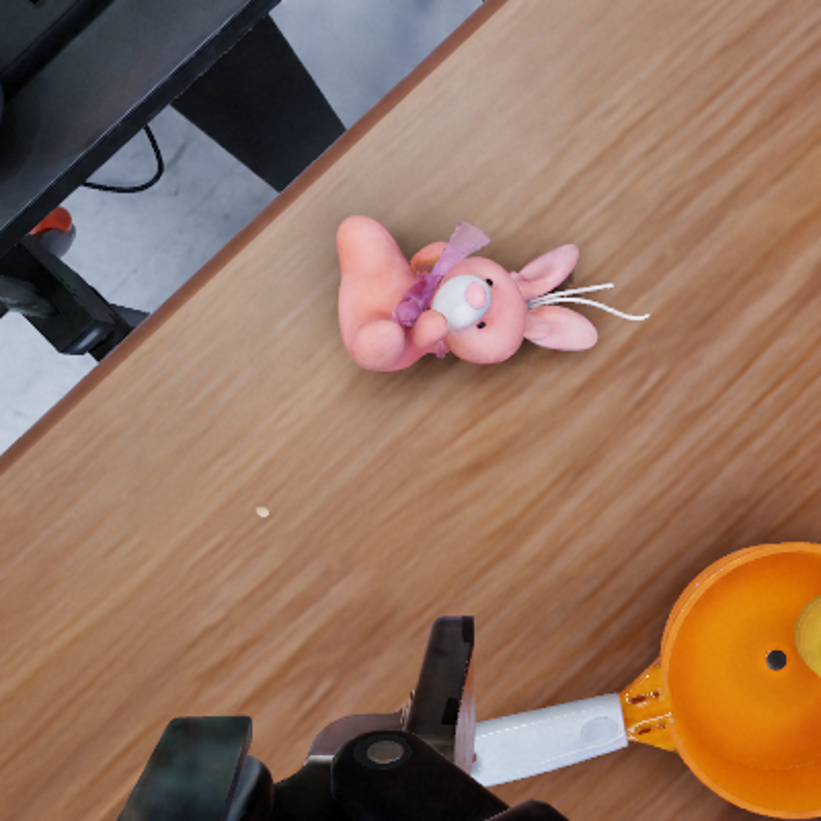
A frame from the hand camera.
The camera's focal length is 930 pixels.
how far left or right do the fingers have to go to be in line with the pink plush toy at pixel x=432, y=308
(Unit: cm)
left: 6.9

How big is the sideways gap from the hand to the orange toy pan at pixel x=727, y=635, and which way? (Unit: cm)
right: 3.1

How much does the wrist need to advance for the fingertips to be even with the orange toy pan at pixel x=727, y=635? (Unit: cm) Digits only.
14.7

